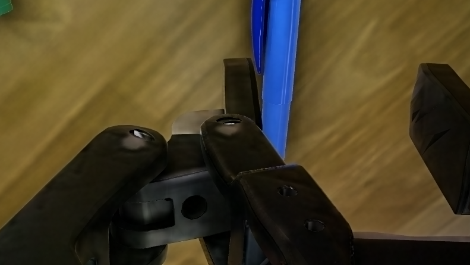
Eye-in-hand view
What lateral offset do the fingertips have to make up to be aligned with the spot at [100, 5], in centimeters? Left: 7.4 cm
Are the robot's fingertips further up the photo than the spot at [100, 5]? No
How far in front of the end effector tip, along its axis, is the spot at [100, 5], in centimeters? 8.0 cm
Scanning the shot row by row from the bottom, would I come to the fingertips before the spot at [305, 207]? No
